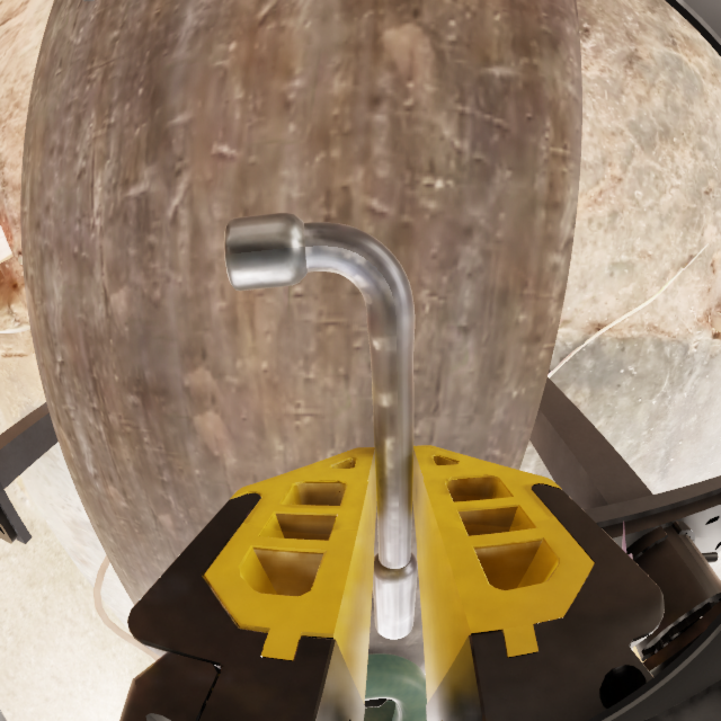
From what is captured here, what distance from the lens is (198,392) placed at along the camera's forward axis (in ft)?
0.492

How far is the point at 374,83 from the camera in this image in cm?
10.5

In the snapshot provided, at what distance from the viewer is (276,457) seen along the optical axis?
0.522ft

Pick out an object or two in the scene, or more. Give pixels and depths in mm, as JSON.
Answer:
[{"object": "white power cord", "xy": [108, 621], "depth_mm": 203}]

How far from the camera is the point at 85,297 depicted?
5.41 inches

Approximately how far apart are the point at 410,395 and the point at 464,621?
2.03 inches

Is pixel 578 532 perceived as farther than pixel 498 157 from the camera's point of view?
No

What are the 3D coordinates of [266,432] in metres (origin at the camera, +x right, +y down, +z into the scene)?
(-0.041, 0.031, 0.155)

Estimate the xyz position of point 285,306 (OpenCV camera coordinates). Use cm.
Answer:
(-2.8, -2.0, 13.5)

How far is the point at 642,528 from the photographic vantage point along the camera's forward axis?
154mm

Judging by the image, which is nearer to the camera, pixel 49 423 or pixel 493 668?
pixel 493 668

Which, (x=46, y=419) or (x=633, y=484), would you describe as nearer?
(x=633, y=484)

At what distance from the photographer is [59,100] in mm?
104

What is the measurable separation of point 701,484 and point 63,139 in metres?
0.414

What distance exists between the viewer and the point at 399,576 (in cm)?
9.4

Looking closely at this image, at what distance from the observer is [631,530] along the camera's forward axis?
0.156m

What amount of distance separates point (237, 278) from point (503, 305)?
10.0cm

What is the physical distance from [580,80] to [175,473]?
10.13 inches
